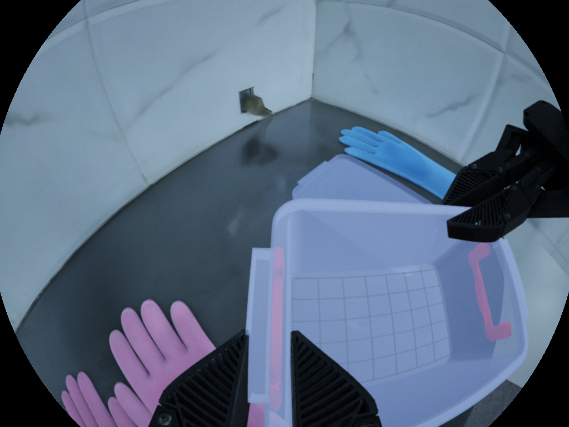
forward distance from the gripper tips along the gripper's axis to the blue glove at 372,147 (mm)	311
the pink glove at 168,346 approach depth from the gripper tips (mm)	53
lateral correction for the blue glove at 372,147	right
TCP centering move for the pink glove at 168,346 (mm; positive means right and down)	[-109, 82]
Vertical end effector aim correction toward the blue glove at 372,147 (wrist cam)	up
